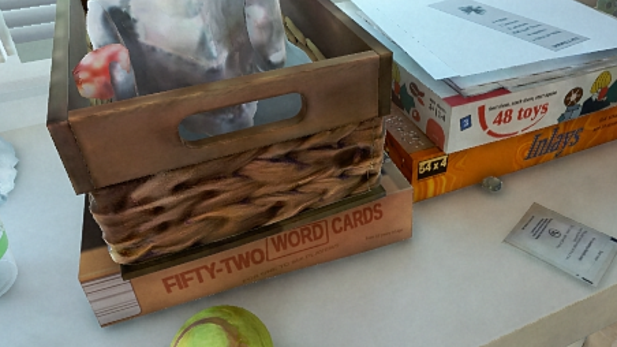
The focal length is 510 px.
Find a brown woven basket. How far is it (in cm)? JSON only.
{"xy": [249, 200], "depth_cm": 32.9}
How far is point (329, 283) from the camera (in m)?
0.396
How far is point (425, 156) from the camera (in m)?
0.444
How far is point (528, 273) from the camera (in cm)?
40.3
